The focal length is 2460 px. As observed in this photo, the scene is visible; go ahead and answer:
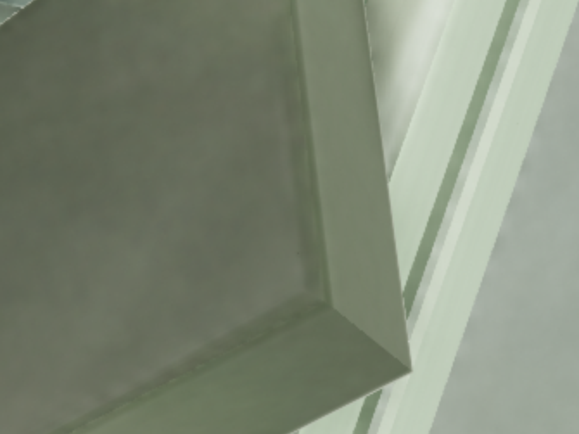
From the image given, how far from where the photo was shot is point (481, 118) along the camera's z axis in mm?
430

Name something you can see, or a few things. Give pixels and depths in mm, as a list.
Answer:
- dark flat box (175, 146): 375 mm

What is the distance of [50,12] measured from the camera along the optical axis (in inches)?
15.53

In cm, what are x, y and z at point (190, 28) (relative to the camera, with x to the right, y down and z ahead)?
(-1.5, -2.9, 38.1)

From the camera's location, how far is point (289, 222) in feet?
1.184

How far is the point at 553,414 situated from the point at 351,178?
0.833 metres

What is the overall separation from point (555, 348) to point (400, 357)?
841 millimetres

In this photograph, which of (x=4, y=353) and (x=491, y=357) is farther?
(x=491, y=357)

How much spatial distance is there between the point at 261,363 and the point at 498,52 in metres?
0.100

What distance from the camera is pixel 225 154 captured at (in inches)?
14.57

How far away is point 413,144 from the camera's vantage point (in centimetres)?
40.5

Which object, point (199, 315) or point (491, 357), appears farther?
point (491, 357)

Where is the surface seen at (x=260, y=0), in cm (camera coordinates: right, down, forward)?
(-0.5, -3.3, 37.8)

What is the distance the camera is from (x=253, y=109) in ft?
1.217

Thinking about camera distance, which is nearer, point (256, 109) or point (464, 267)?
point (256, 109)

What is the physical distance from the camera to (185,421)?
37.3cm

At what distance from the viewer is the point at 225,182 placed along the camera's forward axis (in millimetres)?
368

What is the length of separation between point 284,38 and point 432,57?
1.62 inches
